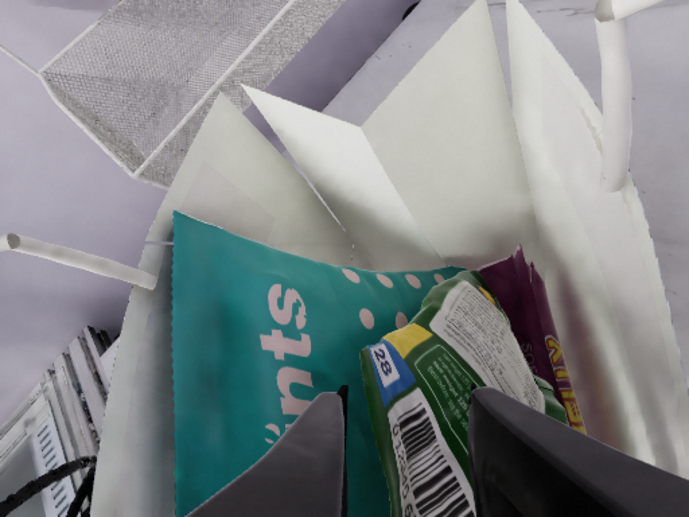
> Checking: how far is the point at [388, 462] from my camera right now?
(1) 5.8 cm
(2) 4.0 cm
(3) 8.4 cm
(3)
> Compare the depth of the point at [685, 115] and the point at [623, 108]. Which is farther?
(1) the point at [623, 108]
(2) the point at [685, 115]
(2)
> Give an estimate of the distance between the point at [533, 233] and the point at [661, 22].
(1) 16.4 cm
(2) 27.9 cm
(2)
> How far away from the viewer does the point at [415, 187] sit?
(1) 56.9 cm
(2) 16.8 cm
(3) 25.2 cm
(4) 37.9 cm
(2)
> distance camera the point at [661, 22]
(1) 19.1 cm
(2) 38.2 cm
(2)
> Tell me if the point at [435, 373] is nearer to the camera than 20 cm.
(1) No
(2) Yes
(2)
